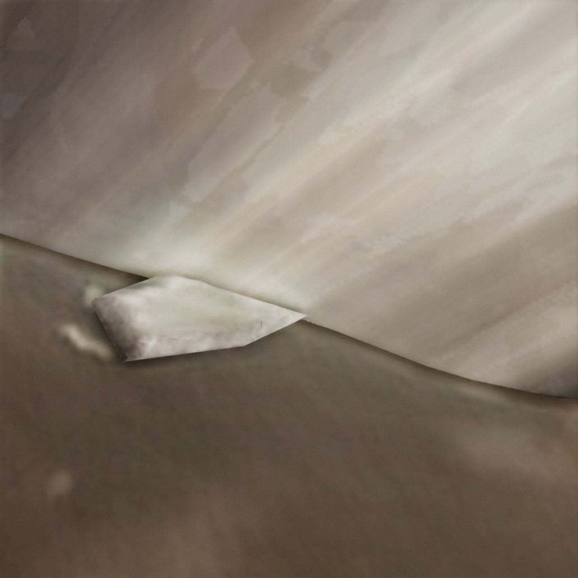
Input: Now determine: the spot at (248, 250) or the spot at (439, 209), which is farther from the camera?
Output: the spot at (248, 250)
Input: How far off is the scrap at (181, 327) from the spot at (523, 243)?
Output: 3.5 in
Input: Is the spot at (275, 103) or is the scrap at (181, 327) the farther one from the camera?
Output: the scrap at (181, 327)
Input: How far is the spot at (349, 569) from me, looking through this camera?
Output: 10.1 in
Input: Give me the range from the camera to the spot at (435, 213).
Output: 10.0 in
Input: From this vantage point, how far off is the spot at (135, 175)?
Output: 11.0 in
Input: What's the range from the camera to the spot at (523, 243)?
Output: 9.8 in
